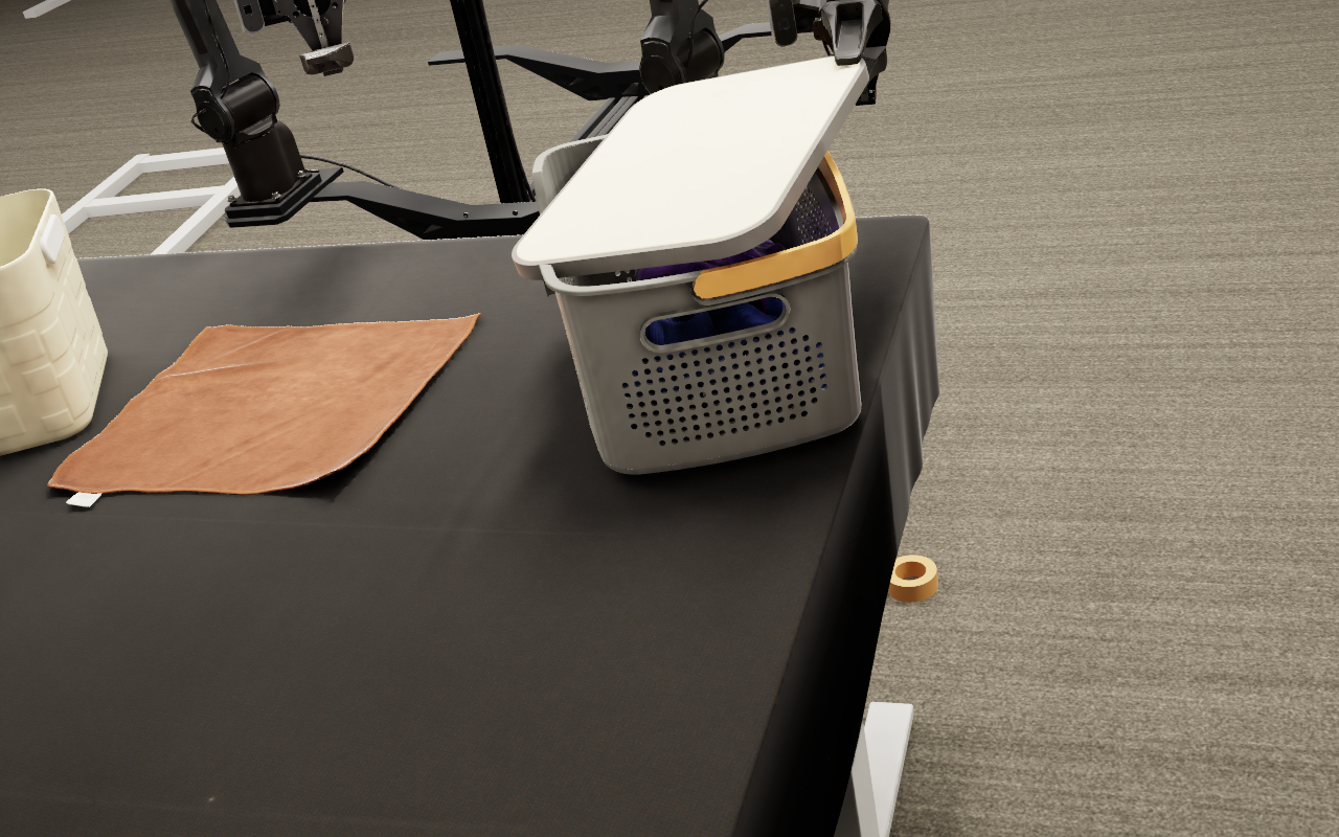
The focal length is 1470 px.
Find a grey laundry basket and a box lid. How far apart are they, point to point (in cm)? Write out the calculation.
Grey laundry basket: pixel (609, 322), depth ≈ 118.8 cm
Box lid: pixel (670, 199), depth ≈ 123.9 cm
Offset across the image ≈ 11.8 cm
Depth offset = 123.9 − 118.8 = 5.1 cm
Distance = √(offset across the image² + depth offset²) = √(11.8² + 5.1²) = 12.9 cm
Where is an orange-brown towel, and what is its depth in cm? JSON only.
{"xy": [269, 403], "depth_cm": 152.8}
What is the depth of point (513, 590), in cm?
117.4
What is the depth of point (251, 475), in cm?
140.2
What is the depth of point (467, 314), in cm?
163.6
